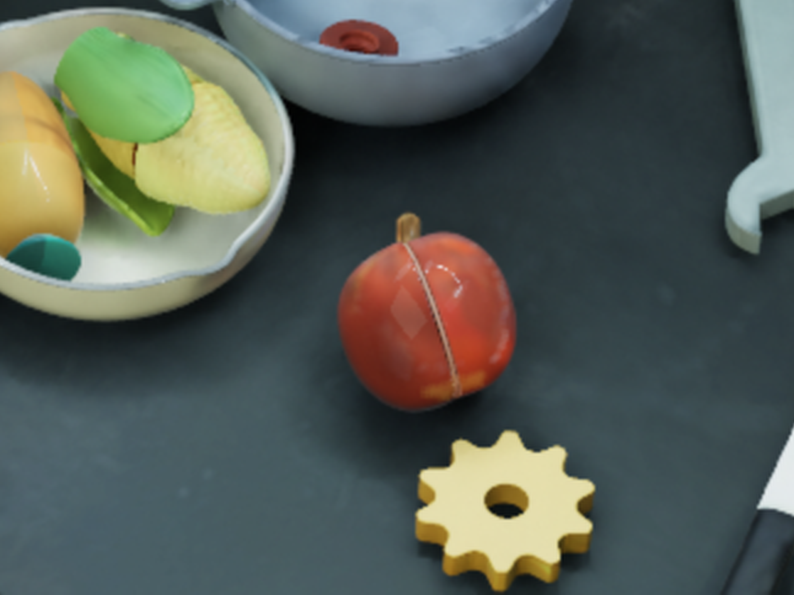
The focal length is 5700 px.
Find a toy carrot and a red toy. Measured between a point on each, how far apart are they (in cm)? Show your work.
Toy carrot: at (47, 224), depth ≈ 174.1 cm
Red toy: at (377, 315), depth ≈ 170.2 cm
Difference across the image ≈ 10.5 cm
Depth difference = 174.1 − 170.2 = 3.9 cm
Distance = √(difference across the image² + depth difference²) = √(10.5² + 3.9²) = 11.2 cm
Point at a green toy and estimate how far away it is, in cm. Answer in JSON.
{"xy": [133, 106], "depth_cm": 175.4}
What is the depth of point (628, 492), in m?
1.72
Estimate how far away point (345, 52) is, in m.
1.76
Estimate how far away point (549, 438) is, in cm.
173.0
